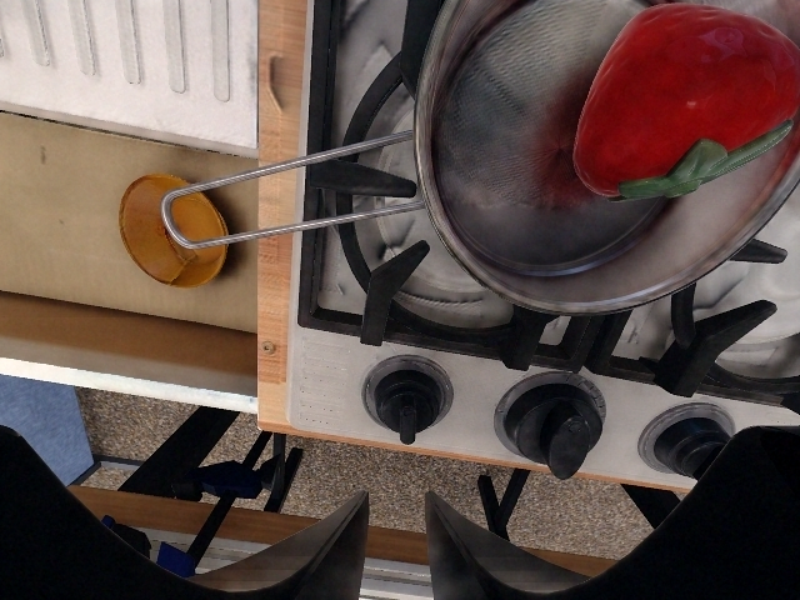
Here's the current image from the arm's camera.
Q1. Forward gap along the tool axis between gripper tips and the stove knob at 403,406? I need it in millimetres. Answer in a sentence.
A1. In the gripper's forward direction, the gap from the tips to the stove knob at 403,406 measures 33 millimeters.

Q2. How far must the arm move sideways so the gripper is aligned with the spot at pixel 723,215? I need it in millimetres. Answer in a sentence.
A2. For the fingers to line up with the spot at pixel 723,215, the hand should shift 92 millimeters right.

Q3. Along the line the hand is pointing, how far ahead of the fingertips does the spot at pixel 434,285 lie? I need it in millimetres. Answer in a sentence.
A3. Only counting the approach direction, the spot at pixel 434,285 is forward of the fingertip plane by 50 millimeters.

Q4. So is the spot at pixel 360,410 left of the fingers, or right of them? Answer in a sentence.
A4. The spot at pixel 360,410 lies to the gripper's left.

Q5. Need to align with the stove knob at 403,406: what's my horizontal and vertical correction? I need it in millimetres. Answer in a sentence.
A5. The horizontal and vertical correction to target the stove knob at 403,406 is 2 millimeters right and 15 millimeters up.

